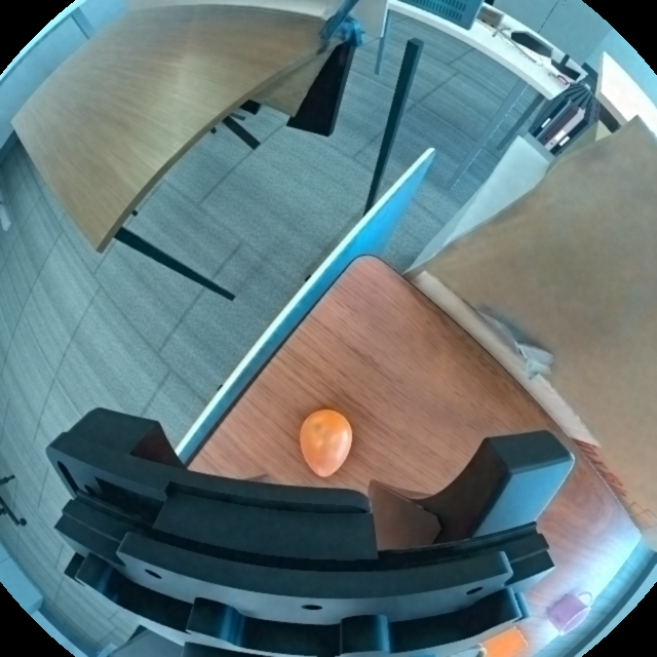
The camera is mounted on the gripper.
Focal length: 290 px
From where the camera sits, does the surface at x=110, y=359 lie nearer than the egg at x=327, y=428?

No

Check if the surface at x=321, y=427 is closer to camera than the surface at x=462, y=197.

Yes

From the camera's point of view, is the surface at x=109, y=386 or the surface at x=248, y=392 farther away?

The surface at x=109, y=386

